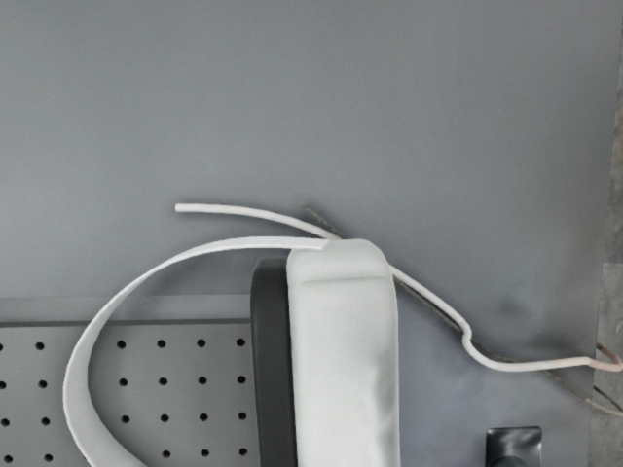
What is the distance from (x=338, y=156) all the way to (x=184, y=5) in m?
0.133

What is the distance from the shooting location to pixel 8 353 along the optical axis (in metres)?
0.270

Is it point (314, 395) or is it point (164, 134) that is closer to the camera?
point (314, 395)

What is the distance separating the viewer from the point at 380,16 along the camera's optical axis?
27.0 cm

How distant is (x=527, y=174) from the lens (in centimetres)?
28.6

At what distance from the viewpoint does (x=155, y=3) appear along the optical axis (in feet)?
0.861

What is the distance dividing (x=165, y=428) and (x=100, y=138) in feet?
0.635

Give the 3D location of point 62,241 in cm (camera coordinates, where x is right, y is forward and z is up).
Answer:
(-16.2, 27.6, -0.5)

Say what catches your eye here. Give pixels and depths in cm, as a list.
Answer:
- headset [347, 321]: 19.7 cm

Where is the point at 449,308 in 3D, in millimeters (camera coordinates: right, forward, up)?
(93, 288, -51)

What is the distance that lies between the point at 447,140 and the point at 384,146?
42 mm

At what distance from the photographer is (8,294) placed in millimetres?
278

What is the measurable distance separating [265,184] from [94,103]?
11.8cm

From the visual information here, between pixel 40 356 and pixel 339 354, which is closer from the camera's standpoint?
pixel 339 354

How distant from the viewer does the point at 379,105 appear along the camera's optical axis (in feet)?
0.906

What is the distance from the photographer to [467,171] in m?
0.284

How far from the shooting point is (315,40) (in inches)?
10.62

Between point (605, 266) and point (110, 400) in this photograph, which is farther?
point (605, 266)
